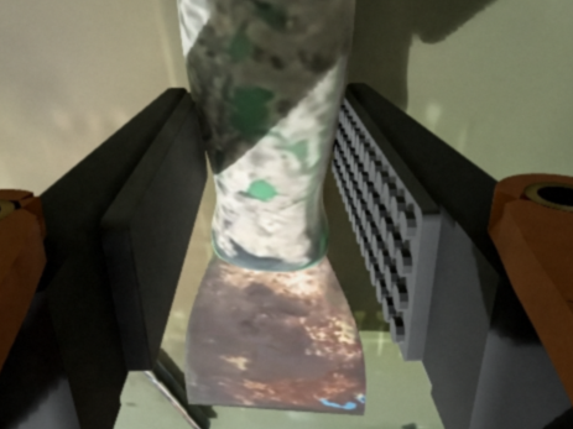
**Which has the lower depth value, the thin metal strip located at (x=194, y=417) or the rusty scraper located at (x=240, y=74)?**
The rusty scraper

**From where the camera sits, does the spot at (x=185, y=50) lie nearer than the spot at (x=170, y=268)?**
No

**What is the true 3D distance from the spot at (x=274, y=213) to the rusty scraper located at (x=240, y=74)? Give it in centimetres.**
Approx. 3.7 centimetres

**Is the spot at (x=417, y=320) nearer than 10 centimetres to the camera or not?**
Yes

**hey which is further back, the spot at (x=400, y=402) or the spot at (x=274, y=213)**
The spot at (x=400, y=402)

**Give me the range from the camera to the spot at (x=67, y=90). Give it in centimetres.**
Approx. 15.1 centimetres

